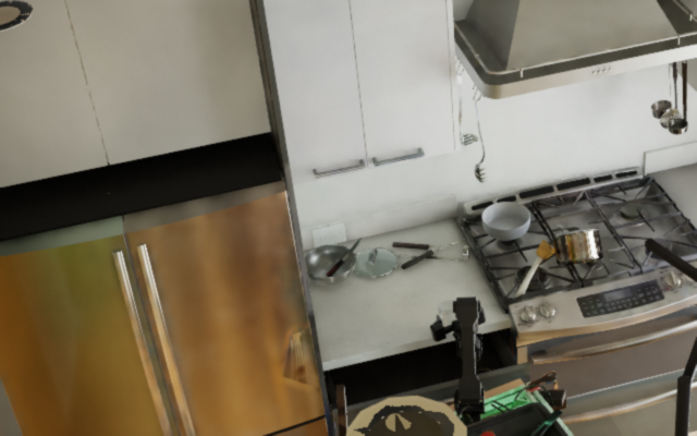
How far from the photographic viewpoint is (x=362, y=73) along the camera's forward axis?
3745 millimetres

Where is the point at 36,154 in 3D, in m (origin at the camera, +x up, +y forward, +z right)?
(0.178, 3.309, -0.871)

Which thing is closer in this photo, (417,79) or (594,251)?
(417,79)

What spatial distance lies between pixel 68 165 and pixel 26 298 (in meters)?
0.390

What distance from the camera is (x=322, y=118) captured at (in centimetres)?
380.6

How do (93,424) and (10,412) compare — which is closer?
(93,424)

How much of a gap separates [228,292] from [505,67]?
1.153 meters

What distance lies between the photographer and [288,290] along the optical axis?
3473 mm

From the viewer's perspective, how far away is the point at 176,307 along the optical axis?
3.384 metres

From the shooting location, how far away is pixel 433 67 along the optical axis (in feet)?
12.429

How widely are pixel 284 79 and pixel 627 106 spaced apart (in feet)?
4.753

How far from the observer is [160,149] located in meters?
3.388

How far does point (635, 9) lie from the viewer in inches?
149.78

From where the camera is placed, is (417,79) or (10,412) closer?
(417,79)

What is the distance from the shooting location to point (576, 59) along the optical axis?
377.3 cm

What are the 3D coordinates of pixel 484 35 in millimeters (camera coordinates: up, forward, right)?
(606, 3936, 450)

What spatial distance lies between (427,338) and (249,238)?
3.030ft

